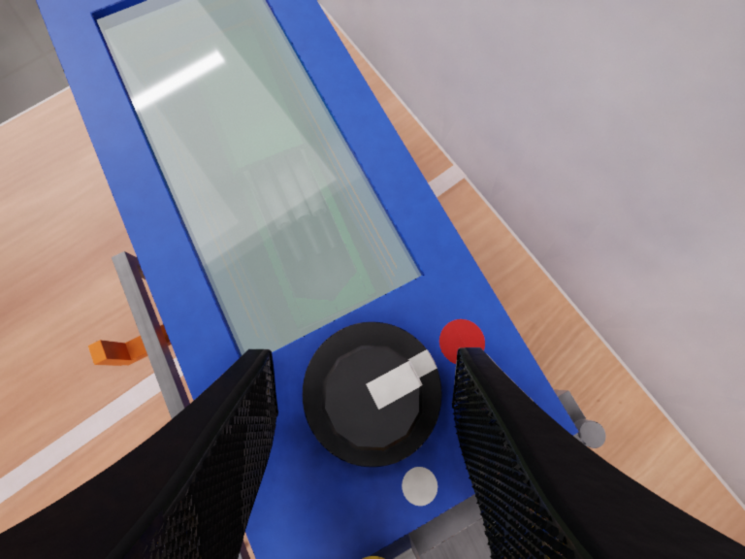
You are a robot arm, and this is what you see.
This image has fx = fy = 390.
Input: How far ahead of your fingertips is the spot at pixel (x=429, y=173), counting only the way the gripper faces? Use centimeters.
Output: Approx. 18.9 cm.
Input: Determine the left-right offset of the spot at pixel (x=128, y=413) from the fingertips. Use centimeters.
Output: Left: 14.3 cm.
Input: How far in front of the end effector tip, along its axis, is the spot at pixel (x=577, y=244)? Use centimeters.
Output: Approx. 11.4 cm.
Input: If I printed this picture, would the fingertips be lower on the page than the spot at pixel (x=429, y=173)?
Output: Yes.
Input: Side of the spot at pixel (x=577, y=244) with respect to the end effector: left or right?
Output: Right.
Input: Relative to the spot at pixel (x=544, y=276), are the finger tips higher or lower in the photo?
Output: Lower.
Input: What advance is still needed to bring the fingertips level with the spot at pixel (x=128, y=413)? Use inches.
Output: Approx. 3.5 in.
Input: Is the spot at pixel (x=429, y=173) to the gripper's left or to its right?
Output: Right.
